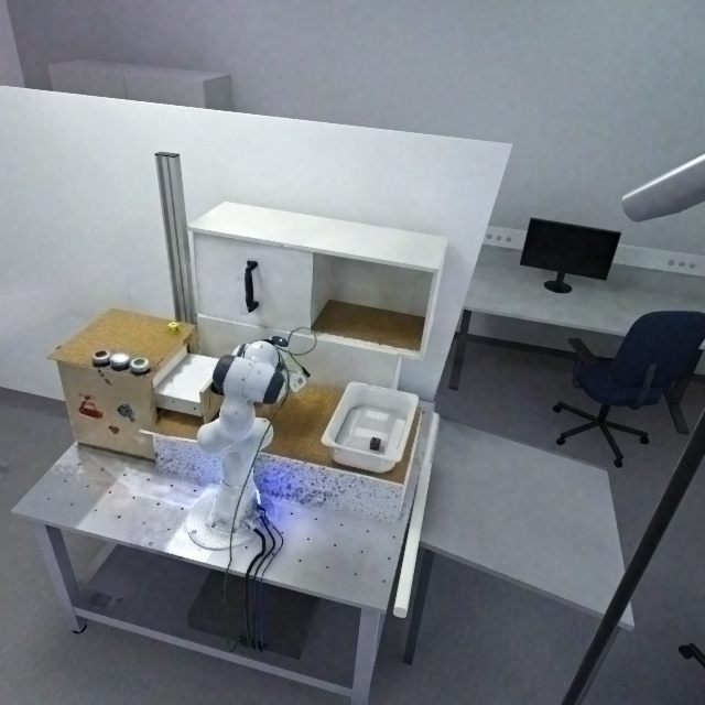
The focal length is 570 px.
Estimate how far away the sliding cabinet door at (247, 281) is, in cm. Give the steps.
Real size ≈ 49.3 cm
Opposite edges: (197, 273), (311, 293)
Apparent size = √((311 - 197)² + (293 - 273)²) = 116 px
Distance from the camera = focal length × real size / apparent size = 570 × 49.3 / 116 = 242.2 cm
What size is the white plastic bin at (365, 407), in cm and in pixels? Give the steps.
Real size ≈ 29.2 cm
Opposite edges: (332, 416), (407, 437)
Apparent size = √((407 - 332)² + (437 - 416)²) = 78 px
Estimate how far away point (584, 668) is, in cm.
93.8
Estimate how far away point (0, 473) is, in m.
3.304
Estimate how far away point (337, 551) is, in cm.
200.7
